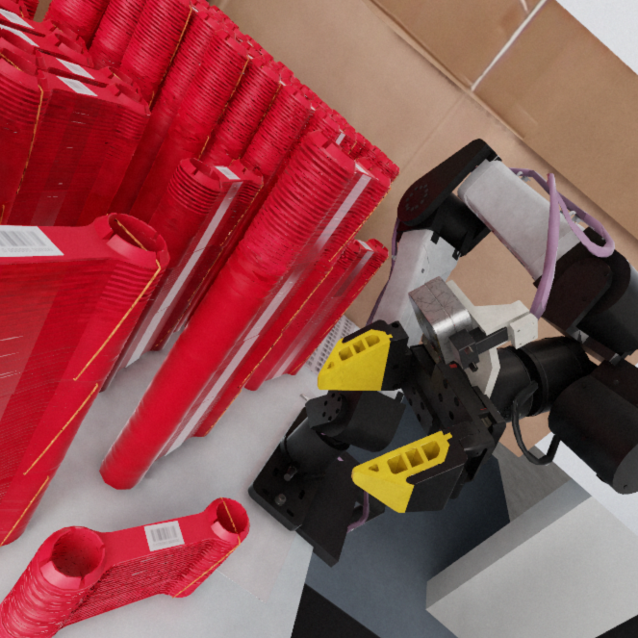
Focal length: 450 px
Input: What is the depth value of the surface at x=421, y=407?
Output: About 0.352 m
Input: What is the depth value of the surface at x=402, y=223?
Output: About 0.554 m
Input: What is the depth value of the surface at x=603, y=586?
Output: About 1.383 m
